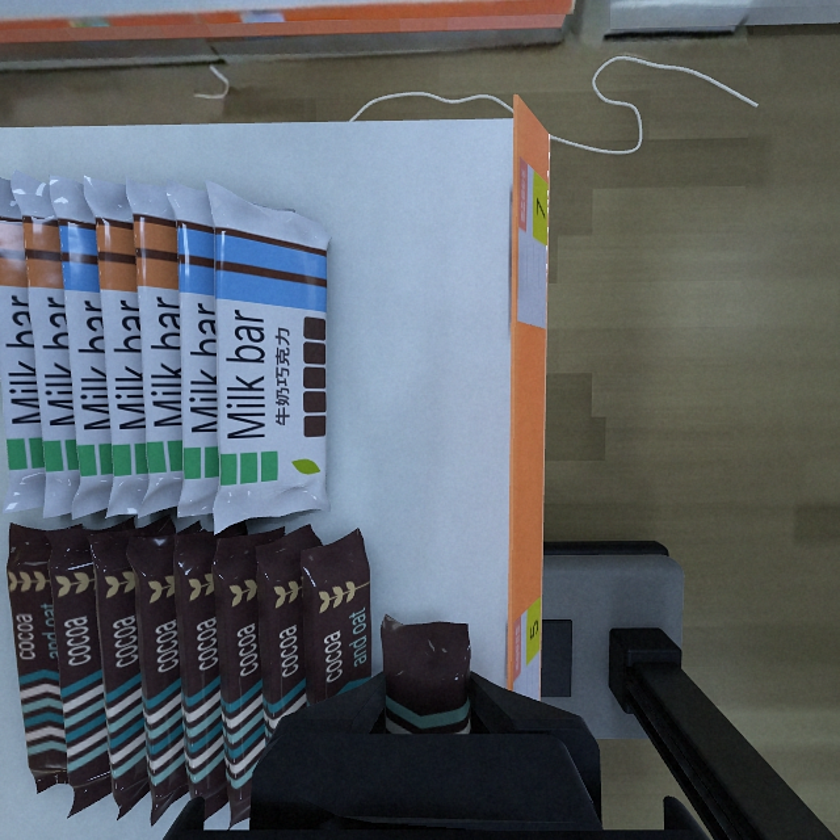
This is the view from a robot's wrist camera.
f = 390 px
The forward offset of the dark bar at pixel 246,727 from the gripper's fingertips along the gripper's axis is 0.030 m.
To center the dark bar at pixel 246,727 on the tool axis, the gripper moves 0.088 m left and 0.037 m down.
To aim the arm at the white bar at pixel 280,273, jog it 0.068 m left and 0.181 m up.
The white bar at pixel 280,273 lies ahead of the gripper tips, along the gripper axis, by 0.008 m.
